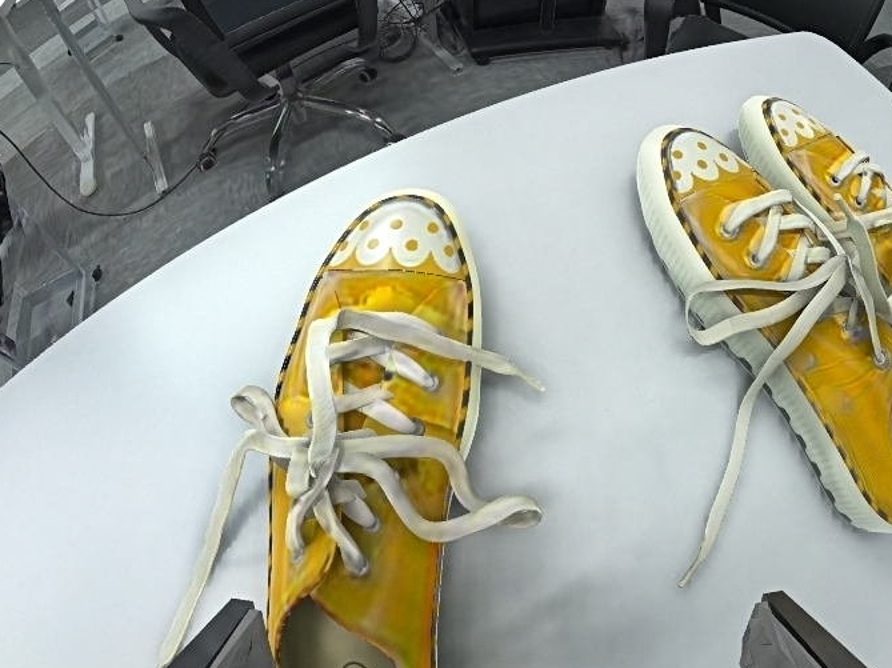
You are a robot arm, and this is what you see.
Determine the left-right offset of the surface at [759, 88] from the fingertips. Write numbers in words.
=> right by twenty-two centimetres
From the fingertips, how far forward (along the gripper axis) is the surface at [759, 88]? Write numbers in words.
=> twenty-eight centimetres
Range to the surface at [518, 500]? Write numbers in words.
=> seventeen centimetres
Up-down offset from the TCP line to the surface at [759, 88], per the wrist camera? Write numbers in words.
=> up by twenty-four centimetres
